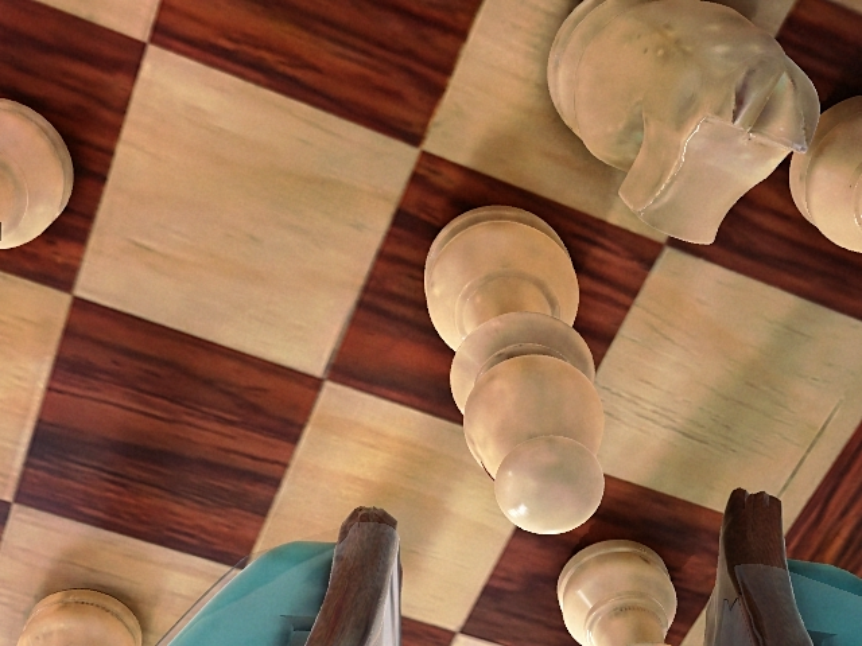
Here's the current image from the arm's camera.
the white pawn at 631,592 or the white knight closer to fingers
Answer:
the white knight
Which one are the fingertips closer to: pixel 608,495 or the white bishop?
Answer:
the white bishop
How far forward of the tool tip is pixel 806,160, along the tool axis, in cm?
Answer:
about 5.4 cm
